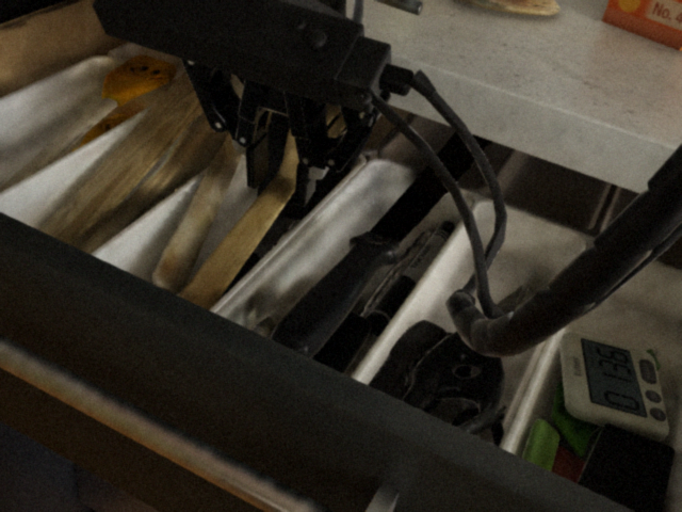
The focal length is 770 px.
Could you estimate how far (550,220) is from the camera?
23.60 inches

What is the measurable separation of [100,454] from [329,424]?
18.3 centimetres

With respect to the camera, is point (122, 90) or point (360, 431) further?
point (122, 90)

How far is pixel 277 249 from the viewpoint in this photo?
0.528m

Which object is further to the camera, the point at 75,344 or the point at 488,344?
the point at 75,344

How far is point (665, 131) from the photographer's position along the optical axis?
49.3 centimetres

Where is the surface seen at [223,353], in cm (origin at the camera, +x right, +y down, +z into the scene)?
(-5.4, 4.5, 35.8)

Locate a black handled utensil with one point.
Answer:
(369,256)

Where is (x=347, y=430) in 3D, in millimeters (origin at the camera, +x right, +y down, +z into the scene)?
(3, 78, 345)

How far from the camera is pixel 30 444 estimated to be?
0.985 meters

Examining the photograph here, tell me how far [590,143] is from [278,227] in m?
0.241

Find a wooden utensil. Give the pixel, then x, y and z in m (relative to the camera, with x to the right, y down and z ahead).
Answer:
(162, 132), at (-0.144, -0.100, 0.626)

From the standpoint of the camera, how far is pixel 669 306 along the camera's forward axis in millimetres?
582

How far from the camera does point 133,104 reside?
0.721 metres

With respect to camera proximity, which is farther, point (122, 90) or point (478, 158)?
point (122, 90)

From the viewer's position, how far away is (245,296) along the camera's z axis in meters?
0.490

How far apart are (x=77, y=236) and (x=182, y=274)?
0.287ft

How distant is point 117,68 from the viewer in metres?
0.692

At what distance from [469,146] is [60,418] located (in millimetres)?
290

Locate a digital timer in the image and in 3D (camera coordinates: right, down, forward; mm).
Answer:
(623, 390), at (182, 87, 498)
